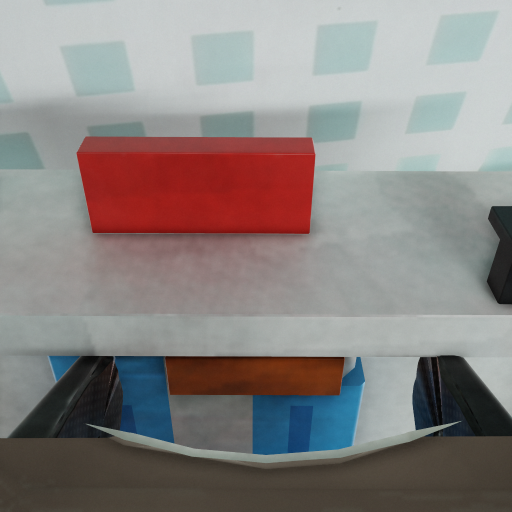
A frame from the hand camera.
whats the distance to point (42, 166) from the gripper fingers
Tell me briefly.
About 257 millimeters from point (42, 166).
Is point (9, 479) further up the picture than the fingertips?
Nope.
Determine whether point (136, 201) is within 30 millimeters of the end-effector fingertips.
nope
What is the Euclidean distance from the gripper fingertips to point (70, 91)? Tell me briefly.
222 millimeters in a straight line.
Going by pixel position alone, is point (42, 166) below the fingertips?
Nope.
